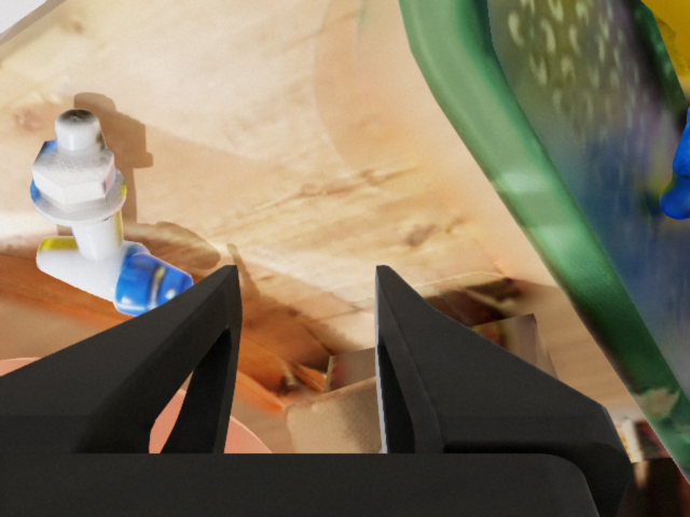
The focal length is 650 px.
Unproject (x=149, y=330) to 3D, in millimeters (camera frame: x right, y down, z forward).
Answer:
(-29, 11, 96)

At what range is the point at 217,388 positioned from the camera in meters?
0.127

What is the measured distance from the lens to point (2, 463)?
63mm

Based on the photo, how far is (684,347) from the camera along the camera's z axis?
0.193 meters

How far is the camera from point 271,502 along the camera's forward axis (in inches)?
2.40

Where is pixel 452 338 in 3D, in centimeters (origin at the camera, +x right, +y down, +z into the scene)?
(1.5, 1.1, 9.2)

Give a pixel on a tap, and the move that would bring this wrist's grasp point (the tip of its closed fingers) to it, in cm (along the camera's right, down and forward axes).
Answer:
(127, 278), offset (-8.7, 0.2, 13.9)

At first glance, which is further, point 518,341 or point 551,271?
point 518,341

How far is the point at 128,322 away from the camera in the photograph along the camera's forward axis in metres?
0.099

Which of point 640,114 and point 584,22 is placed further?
point 640,114

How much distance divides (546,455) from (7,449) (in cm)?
5.4

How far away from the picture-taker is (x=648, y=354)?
0.174 m

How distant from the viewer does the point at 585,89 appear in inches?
6.11

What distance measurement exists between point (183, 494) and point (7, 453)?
0.019m

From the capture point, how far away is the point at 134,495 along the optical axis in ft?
0.202

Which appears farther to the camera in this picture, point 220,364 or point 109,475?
point 220,364

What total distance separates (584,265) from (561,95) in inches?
1.59
